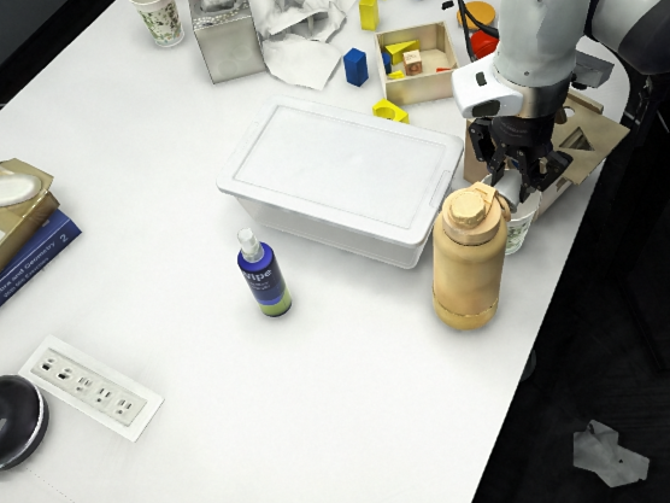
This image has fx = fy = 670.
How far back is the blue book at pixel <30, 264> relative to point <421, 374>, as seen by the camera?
about 16 centimetres
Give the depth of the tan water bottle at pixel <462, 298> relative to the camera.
about 88 centimetres
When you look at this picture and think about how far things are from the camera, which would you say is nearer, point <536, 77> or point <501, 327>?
point <536, 77>
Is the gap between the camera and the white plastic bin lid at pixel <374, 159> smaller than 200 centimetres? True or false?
true
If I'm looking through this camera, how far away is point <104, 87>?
about 134 centimetres
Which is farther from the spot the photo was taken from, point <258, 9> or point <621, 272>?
point <621, 272>
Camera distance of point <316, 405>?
about 93 centimetres
